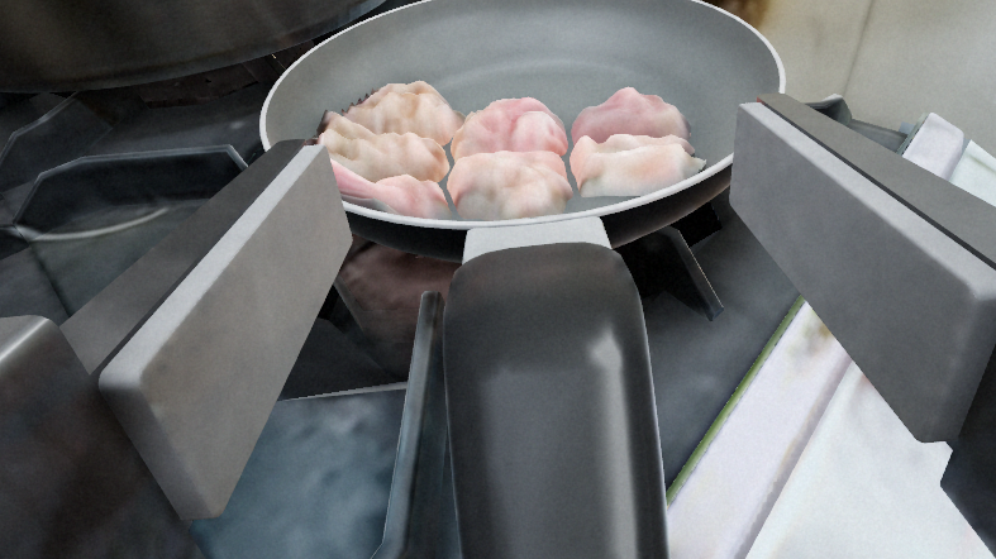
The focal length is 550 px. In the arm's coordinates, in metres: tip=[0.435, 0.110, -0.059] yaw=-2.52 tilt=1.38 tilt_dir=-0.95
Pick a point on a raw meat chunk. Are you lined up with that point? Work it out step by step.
Raw meat chunk: at (622, 154)
Where the gripper would land, going straight down: (545, 270)
Offset right in the picture ≈ 0.031 m
Offset up in the picture ≈ 0.086 m
Picture right, in the arm's axes = (cos(yaw), sin(yaw)) = (cos(-2.52), sin(-2.52)) = (-0.813, -0.582)
Picture up, in the arm's axes = (-sin(yaw), cos(yaw)) = (0.582, -0.813)
Move = offset right × picture right + offset up × picture up = 0.031 × (-0.813, -0.582) + 0.086 × (0.582, -0.813) = (0.025, -0.088) m
Goal = tip + move = (0.435, 0.110) + (0.025, -0.088) = (0.460, 0.022) m
Distance to move = √(0.025² + (-0.088)²) = 0.091 m
Lined up (within 0.02 m)? 0.091 ≥ 0.02, so no
